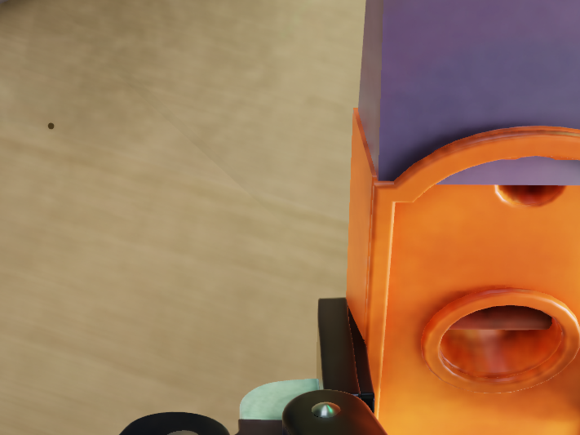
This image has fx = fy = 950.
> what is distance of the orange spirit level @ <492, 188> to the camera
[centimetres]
It's roughly 12.8 centimetres from the lens.
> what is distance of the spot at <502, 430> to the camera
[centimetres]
It's roughly 16.5 centimetres from the lens.
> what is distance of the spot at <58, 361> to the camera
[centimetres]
It's roughly 35.6 centimetres from the lens.
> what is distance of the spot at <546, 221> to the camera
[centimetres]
It's roughly 13.2 centimetres from the lens.
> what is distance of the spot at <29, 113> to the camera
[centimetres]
It's roughly 34.9 centimetres from the lens.
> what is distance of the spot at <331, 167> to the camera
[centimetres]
It's roughly 33.7 centimetres from the lens.
